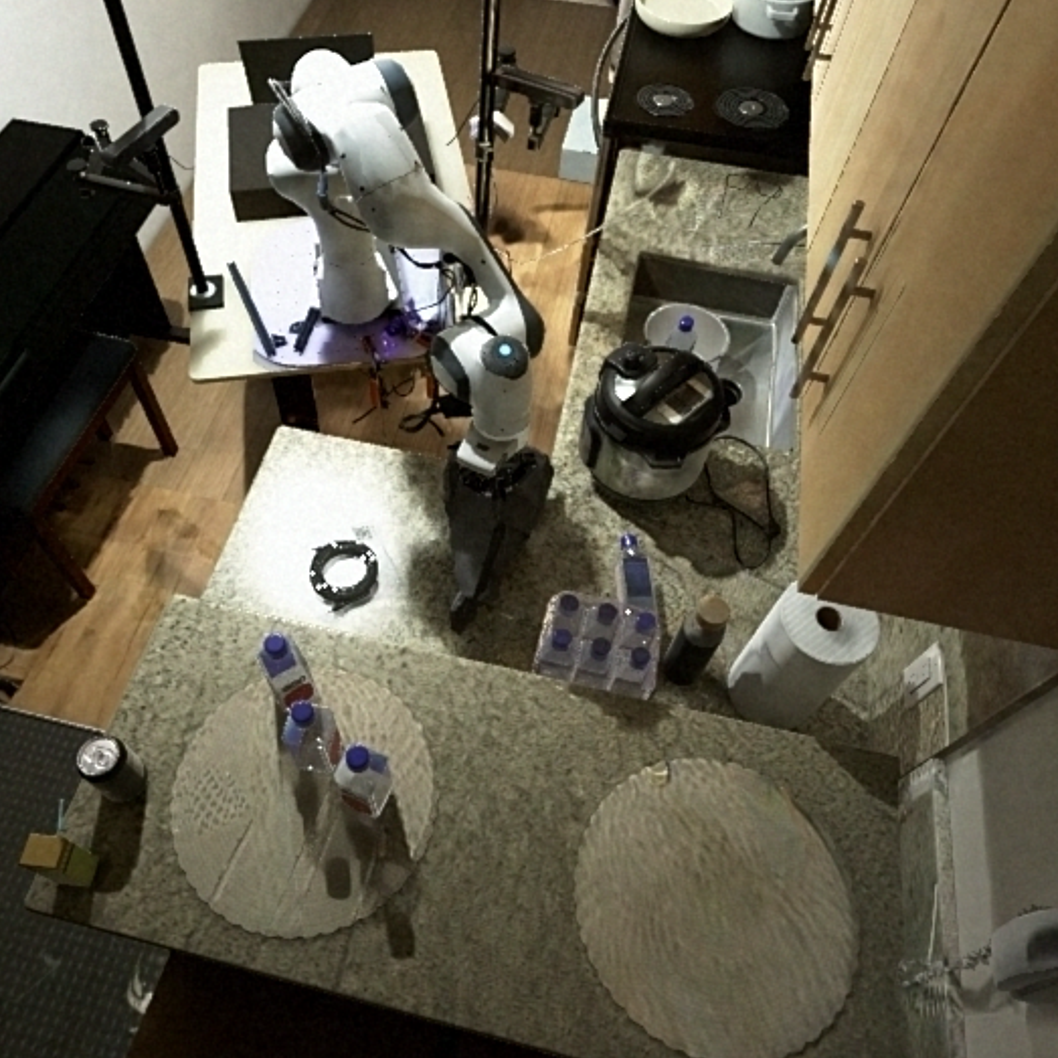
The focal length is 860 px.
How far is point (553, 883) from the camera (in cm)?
119.9
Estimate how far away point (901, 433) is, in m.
0.718
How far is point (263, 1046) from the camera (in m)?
1.380
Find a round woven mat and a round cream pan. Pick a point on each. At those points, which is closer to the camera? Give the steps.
Round woven mat: pixel (739, 856), depth: about 121.9 cm
Round cream pan: pixel (692, 17), depth: about 253.6 cm
Depths: 121.9 < 253.6
Closer to the camera: round woven mat
